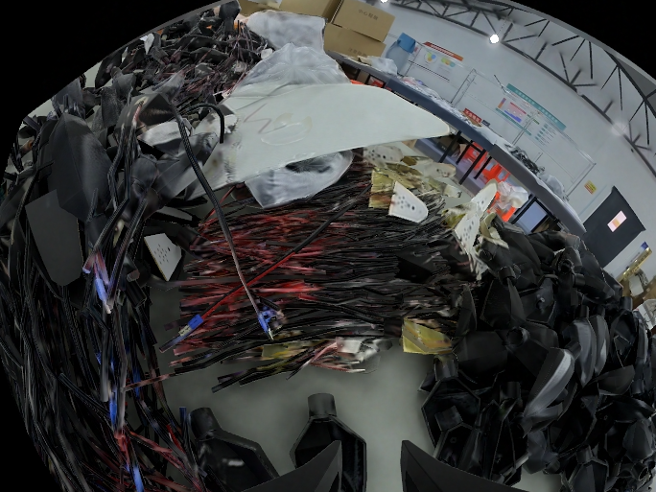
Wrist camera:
| the small white bag at 269,191 position wrt fingertips | left: 0.07m, up: 0.14m, forward: 0.08m |
| the white plastic sheet at 363,122 distance (gripper tips) | 0.27m |
| measured fingertip distance to point 603,294 | 0.28m |
| in-hand camera vertical offset from the gripper's centerline to the housing at 577,418 | down: 0.06m |
| fingers to the housing at 577,418 forward along the gripper's axis | 0.07m |
| lateral gap from the gripper to the housing at 577,418 | right: 0.20m |
